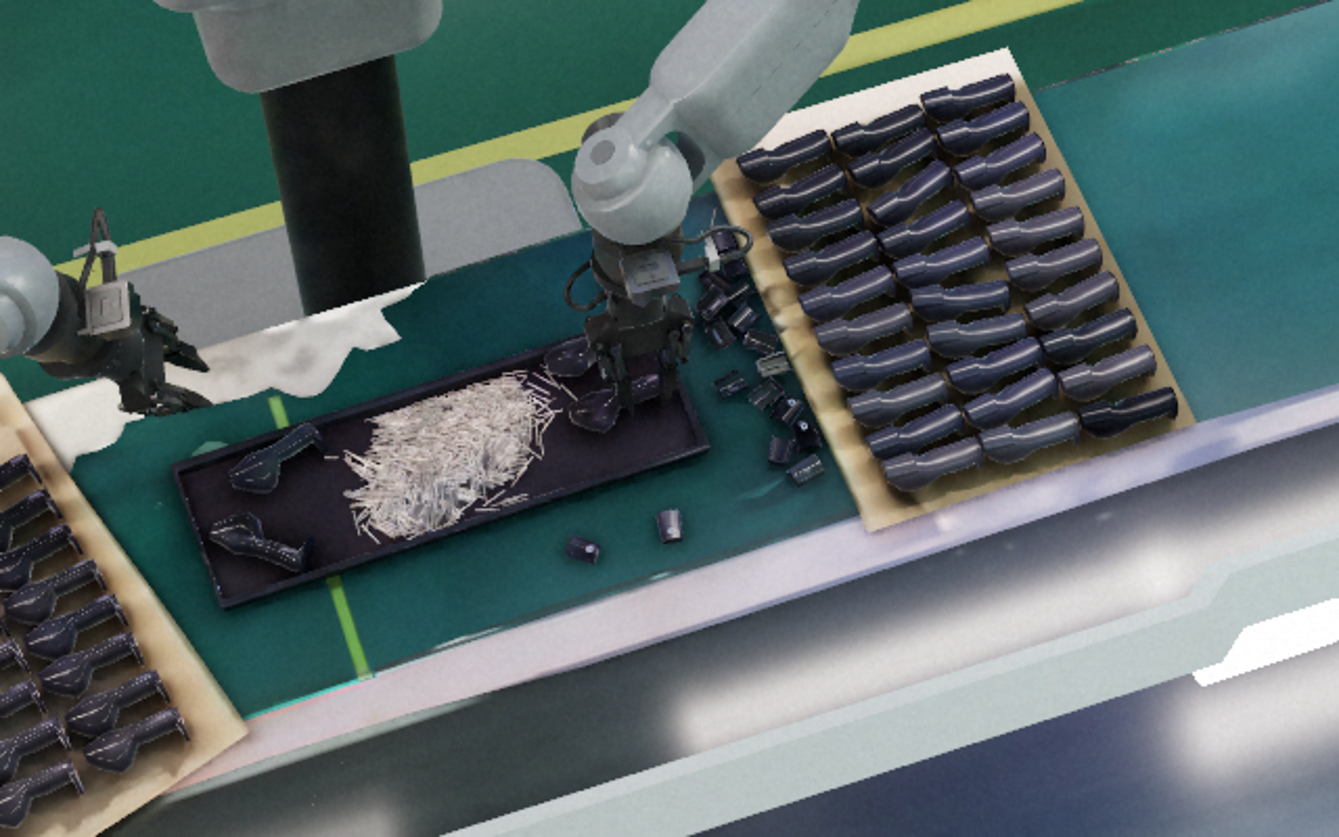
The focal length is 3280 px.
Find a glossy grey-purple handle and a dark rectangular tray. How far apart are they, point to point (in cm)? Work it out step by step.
Glossy grey-purple handle: at (1078, 388), depth ≈ 293.6 cm
Dark rectangular tray: at (632, 442), depth ≈ 295.4 cm
Gap across the image ≈ 40.2 cm
Depth gap = 295.4 - 293.6 = 1.8 cm
Distance = sqrt(gap across the image^2 + depth gap^2) = sqrt(40.2^2 + 1.8^2) = 40.2 cm
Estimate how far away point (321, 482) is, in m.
2.937
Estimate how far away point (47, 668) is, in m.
2.823
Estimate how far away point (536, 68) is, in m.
4.128
